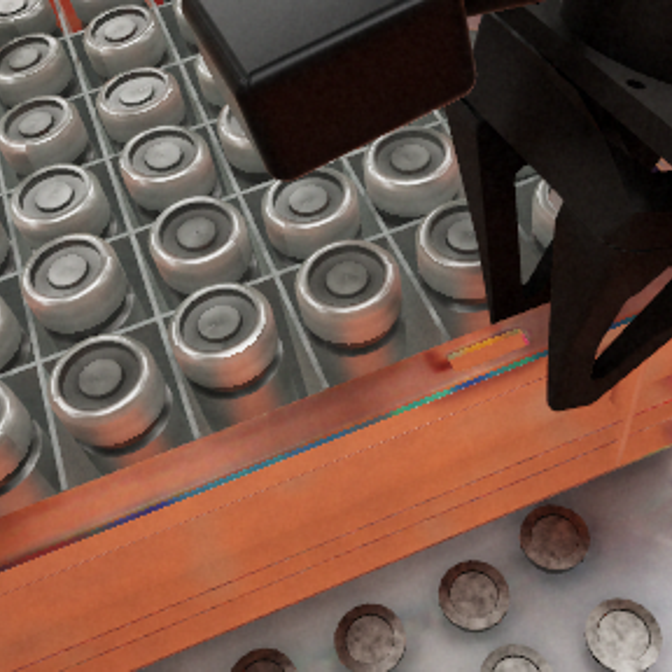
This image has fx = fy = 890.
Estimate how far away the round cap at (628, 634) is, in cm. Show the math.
Physical size ≈ 2.4 cm
Endpoints: (586, 634), (662, 634)
Size in the image = 662 − 586 = 76 px
Distance from the camera = focal length × physical size / size in the image = 890 × 2.4 / 76 = 28.1 cm
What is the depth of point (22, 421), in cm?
26.4
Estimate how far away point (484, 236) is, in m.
0.243
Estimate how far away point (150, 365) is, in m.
0.264
